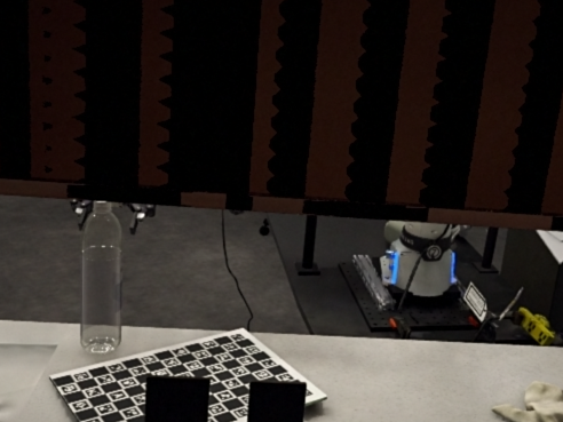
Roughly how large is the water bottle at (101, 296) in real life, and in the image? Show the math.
Real size ≈ 26.7 cm
Edge pixels: (101, 211), (101, 353)
Size in pixels = 353 − 211 = 142 px
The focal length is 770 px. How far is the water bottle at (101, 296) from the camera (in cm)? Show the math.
Distance from the camera = focal length × real size ÷ size in pixels = 770 × 26.7 ÷ 142 = 144.8 cm
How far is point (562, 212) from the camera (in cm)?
84.3
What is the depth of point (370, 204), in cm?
81.2
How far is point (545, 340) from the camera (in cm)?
171.6
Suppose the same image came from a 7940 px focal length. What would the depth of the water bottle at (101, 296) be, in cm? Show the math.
Distance from the camera = focal length × real size ÷ size in pixels = 7940 × 26.7 ÷ 142 = 1492.9 cm
